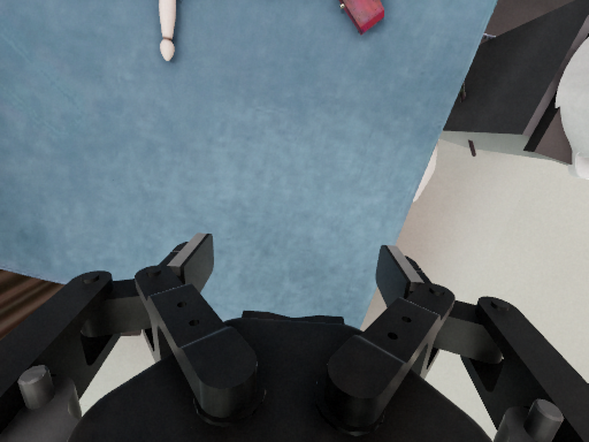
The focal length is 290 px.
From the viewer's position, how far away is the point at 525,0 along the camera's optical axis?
72.9 centimetres

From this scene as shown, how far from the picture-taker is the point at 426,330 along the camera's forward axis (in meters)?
0.074

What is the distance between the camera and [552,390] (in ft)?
0.213

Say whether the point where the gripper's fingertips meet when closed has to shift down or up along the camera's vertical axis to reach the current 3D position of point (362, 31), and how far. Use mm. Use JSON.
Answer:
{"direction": "up", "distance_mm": 202}

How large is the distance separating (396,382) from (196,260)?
0.090 m

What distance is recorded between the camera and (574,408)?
2.41 inches

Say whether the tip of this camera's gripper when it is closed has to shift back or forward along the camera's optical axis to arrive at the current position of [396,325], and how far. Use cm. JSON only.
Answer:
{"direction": "back", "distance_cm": 7.7}

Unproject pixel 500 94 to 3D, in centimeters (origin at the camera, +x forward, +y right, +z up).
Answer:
(37.1, 26.9, 16.4)

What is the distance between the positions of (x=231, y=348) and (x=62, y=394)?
0.041m

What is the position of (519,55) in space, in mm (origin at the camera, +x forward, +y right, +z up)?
(359, 283, 208)

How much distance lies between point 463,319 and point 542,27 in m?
0.423

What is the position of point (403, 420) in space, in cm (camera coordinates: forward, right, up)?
(5.7, 2.2, -4.0)

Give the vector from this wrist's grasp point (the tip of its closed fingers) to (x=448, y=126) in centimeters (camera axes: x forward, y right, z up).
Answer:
(33.3, 26.1, 17.8)

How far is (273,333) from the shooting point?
0.078m

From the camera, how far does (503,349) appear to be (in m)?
0.081

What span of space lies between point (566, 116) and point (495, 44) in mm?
205

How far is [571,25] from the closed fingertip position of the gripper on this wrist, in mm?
384

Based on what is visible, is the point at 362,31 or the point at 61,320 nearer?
the point at 61,320

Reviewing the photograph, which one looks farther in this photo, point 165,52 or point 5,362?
point 165,52

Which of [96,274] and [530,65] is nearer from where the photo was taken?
[96,274]

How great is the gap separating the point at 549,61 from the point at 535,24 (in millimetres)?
79

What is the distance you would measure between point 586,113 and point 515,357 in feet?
1.063

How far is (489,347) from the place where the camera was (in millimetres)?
95

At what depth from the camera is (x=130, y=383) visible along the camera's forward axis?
0.062 meters

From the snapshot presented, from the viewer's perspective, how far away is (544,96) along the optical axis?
30.1 cm

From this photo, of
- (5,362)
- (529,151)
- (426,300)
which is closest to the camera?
(5,362)

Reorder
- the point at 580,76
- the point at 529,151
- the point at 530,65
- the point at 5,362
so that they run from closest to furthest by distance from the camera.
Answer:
the point at 5,362
the point at 580,76
the point at 529,151
the point at 530,65
